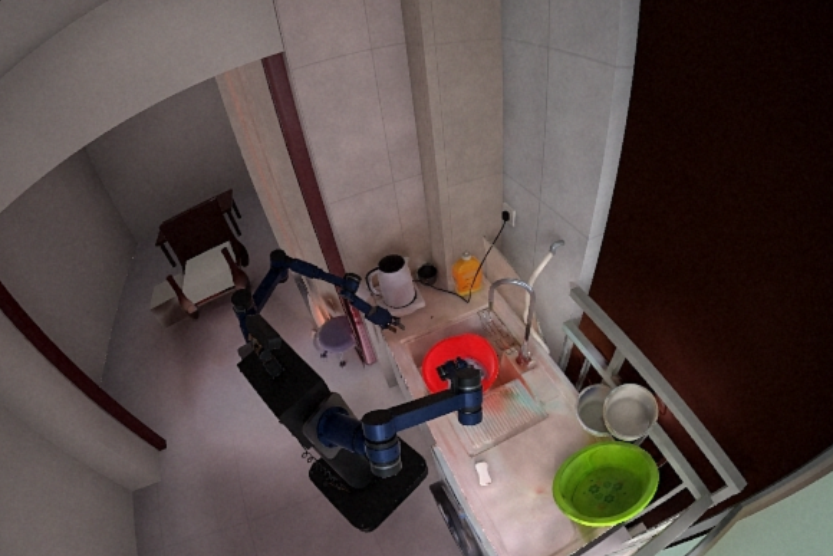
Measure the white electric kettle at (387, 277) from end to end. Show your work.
Physical size ≈ 25.0 cm
Edge pixels: (384, 256), (393, 307)
Apparent size = √((393 - 384)² + (307 - 256)²) = 52 px
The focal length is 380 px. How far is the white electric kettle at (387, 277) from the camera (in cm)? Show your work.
Distance from the camera = focal length · physical size / apparent size = 380 · 25.0 / 52 = 182.7 cm
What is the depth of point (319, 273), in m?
1.51
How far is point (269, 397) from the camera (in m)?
1.04
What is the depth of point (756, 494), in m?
0.84
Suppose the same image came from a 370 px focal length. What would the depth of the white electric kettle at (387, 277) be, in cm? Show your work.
Distance from the camera = focal length · physical size / apparent size = 370 · 25.0 / 52 = 177.9 cm
